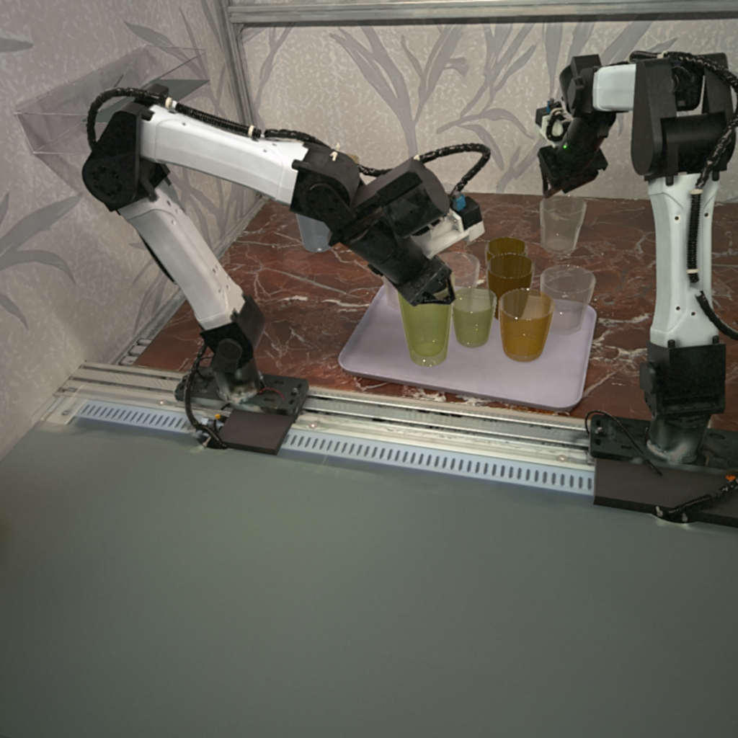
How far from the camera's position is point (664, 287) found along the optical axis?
0.776m

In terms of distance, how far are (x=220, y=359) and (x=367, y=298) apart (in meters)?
0.380

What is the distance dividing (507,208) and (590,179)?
333 mm

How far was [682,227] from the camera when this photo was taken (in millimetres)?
742

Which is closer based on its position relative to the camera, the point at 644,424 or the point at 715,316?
the point at 715,316

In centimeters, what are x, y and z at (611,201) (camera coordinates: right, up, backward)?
(52.2, 36.1, -142.2)

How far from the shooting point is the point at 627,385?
98.3 centimetres

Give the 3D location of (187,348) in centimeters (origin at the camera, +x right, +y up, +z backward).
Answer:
(-31.6, 3.6, -114.7)

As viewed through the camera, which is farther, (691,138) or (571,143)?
(571,143)

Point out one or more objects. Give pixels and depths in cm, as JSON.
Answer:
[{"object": "amber short glass", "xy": [514, 306], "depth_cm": 104.4}, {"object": "light green short glass", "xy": [478, 323], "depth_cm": 103.0}, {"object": "clear glass", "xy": [561, 218], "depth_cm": 121.8}]

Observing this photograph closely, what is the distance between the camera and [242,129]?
731mm

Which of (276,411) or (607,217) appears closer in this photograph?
(276,411)

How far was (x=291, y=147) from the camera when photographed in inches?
29.62

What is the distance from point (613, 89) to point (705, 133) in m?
0.190

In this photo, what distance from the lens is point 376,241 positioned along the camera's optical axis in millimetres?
777

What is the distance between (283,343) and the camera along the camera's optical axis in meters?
1.135

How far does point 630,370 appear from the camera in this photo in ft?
3.308

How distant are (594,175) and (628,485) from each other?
0.553 metres
